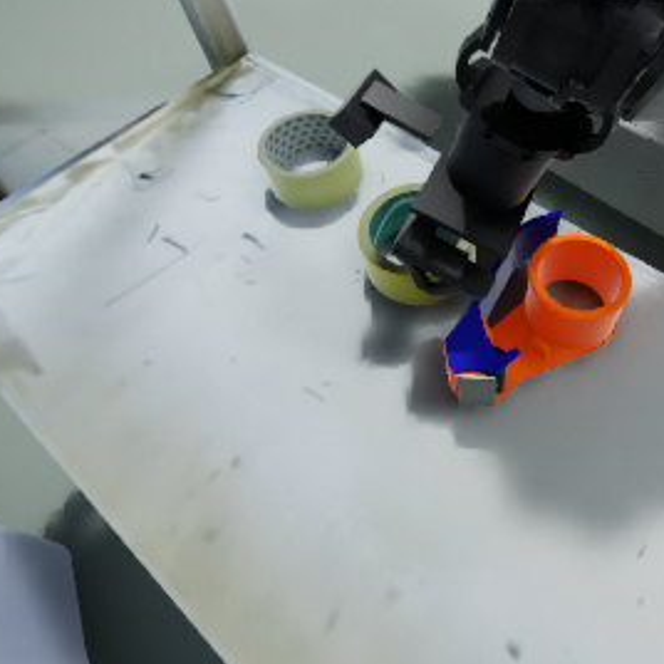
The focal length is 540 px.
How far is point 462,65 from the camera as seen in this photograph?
0.777 feet

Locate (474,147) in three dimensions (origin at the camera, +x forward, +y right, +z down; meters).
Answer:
(0.272, 0.081, -0.110)

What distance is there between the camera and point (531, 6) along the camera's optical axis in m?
0.181

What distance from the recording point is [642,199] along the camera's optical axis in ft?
2.573

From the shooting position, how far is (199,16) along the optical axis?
577mm

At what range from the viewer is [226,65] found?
0.633m

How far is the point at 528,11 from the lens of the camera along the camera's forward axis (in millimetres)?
183

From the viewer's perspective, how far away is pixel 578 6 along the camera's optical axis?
17.7 cm

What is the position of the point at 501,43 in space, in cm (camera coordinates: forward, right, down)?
(19.9, 7.3, -13.0)

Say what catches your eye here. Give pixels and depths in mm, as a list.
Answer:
- pale yellow tape roll (278, 144): 520 mm

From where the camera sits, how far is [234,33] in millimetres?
610
